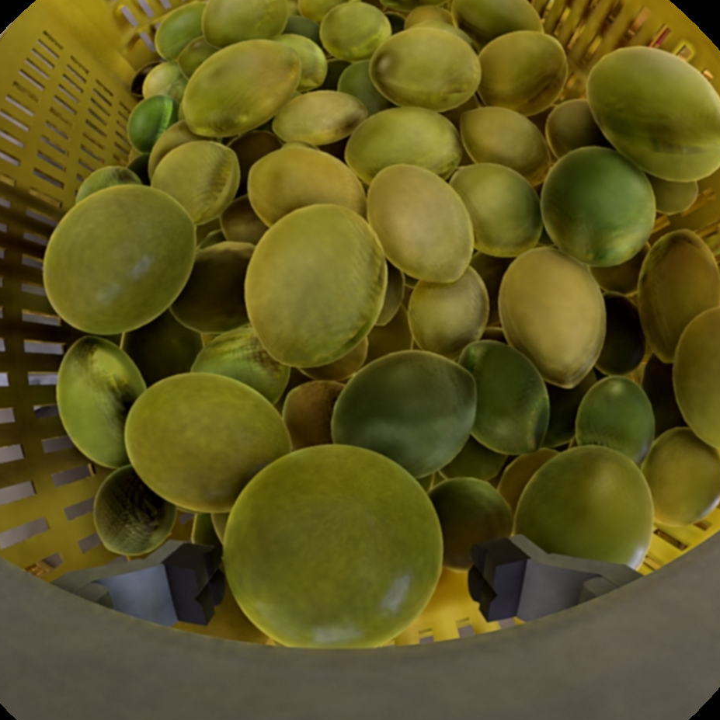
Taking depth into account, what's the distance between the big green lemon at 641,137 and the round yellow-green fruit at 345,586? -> roughly 0.160m
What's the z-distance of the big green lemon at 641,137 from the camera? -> roughly 0.070m
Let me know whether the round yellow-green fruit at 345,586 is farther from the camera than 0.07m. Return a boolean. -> false
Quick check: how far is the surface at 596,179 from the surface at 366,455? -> roughly 0.123m
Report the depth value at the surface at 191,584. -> roughly 0.059m
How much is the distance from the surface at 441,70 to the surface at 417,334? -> roughly 0.130m
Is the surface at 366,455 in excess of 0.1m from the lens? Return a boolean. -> false
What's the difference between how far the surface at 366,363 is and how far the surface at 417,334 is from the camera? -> roughly 0.030m
